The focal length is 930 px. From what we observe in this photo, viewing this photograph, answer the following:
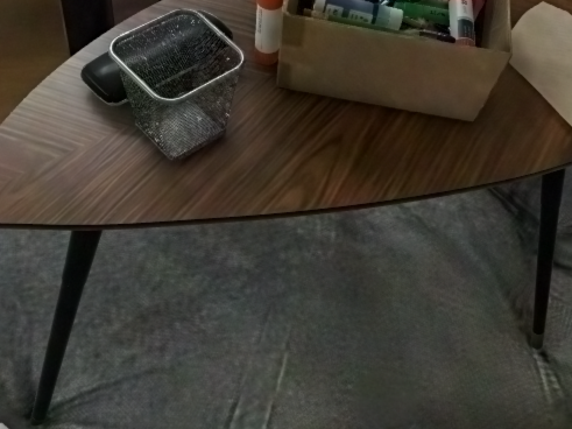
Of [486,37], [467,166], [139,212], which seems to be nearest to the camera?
[139,212]

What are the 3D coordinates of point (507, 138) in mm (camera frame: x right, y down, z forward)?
(238, -82, 975)

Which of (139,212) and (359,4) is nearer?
(139,212)

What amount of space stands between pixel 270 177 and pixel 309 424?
1.483 feet

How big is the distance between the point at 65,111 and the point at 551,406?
0.779 m

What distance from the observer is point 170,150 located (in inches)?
35.68

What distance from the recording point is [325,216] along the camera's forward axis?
147.1 cm

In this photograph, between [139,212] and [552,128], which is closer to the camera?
[139,212]

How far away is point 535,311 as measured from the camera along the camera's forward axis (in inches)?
52.81

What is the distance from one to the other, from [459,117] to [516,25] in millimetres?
181

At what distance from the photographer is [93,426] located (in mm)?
1255

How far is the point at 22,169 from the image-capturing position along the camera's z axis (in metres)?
0.909

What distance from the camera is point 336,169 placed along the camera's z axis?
93.4cm

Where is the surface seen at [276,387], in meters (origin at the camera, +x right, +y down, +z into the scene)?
(-0.011, 0.234, 1.280)

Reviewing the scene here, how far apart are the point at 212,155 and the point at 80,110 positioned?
14.3cm

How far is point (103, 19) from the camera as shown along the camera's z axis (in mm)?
1626

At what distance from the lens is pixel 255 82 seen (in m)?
0.998
